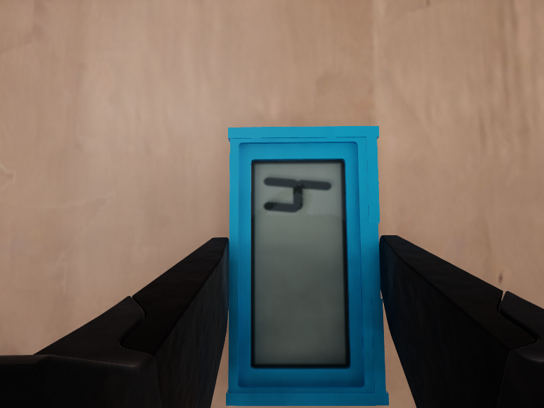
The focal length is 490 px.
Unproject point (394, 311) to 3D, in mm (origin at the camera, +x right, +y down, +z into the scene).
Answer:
(24, 21, 97)

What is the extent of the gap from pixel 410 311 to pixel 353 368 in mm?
21

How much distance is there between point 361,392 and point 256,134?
0.192ft

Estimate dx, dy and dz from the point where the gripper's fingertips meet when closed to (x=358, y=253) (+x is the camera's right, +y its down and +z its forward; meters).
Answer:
(0.011, -0.002, -0.007)

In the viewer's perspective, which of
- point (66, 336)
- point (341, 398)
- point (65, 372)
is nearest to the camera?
point (65, 372)

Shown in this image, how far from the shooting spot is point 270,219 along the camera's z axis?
4.24 inches

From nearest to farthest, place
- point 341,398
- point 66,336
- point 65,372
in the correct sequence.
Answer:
point 65,372
point 66,336
point 341,398

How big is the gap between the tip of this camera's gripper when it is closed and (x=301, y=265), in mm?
5

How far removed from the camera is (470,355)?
6.8cm

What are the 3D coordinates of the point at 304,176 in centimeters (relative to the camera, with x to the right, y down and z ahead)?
(0.7, -0.6, 10.9)

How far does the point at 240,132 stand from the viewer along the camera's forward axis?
107 millimetres

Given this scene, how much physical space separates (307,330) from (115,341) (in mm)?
51

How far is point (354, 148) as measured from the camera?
0.108m

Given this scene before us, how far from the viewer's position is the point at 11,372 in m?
0.035

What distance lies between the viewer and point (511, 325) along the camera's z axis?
65 mm

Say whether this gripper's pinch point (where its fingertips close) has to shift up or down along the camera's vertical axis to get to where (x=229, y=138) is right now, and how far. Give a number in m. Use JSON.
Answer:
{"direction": "up", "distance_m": 0.027}

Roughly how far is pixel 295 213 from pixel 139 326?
4.9cm

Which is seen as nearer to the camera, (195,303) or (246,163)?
(195,303)

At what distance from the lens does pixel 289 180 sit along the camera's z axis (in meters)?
0.109

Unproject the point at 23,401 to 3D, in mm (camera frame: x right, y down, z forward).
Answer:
(-19, 15, 36)

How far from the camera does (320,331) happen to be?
10.4cm

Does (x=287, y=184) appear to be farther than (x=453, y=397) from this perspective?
Yes

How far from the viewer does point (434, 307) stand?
0.079 metres

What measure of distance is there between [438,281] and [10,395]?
2.54 inches

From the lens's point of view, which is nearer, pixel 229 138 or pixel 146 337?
pixel 146 337

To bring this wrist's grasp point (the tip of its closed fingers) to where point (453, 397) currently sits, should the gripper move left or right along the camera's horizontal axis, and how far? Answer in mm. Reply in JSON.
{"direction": "right", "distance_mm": 20}
